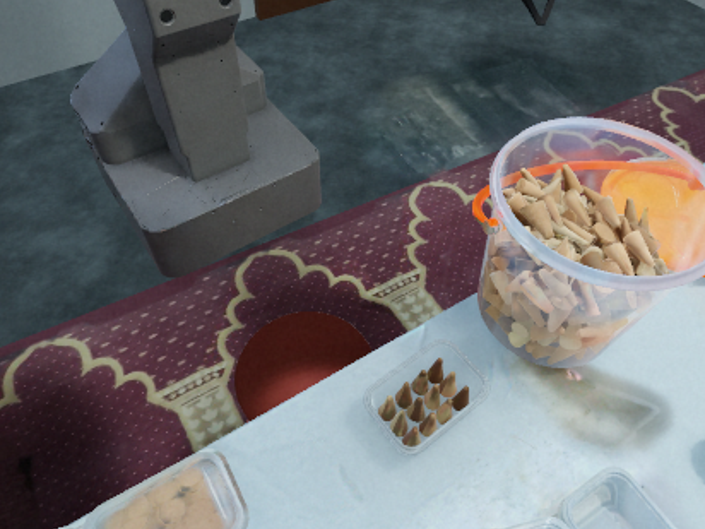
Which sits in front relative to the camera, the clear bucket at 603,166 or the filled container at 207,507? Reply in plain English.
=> The filled container is in front.
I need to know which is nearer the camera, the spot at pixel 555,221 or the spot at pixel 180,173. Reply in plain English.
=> Going with the spot at pixel 555,221.
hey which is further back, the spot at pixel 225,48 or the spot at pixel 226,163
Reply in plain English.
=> Looks like the spot at pixel 226,163.
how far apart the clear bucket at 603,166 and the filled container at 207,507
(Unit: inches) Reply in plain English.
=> Just about 19.6 in.
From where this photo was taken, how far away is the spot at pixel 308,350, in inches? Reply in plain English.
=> About 38.8 in from the camera.
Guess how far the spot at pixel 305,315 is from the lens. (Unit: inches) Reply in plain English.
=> Its depth is about 40.5 in.
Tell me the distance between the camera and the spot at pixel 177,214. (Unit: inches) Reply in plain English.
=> About 52.1 in from the camera.
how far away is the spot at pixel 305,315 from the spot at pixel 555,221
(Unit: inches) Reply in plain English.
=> Looks like 23.2 in.
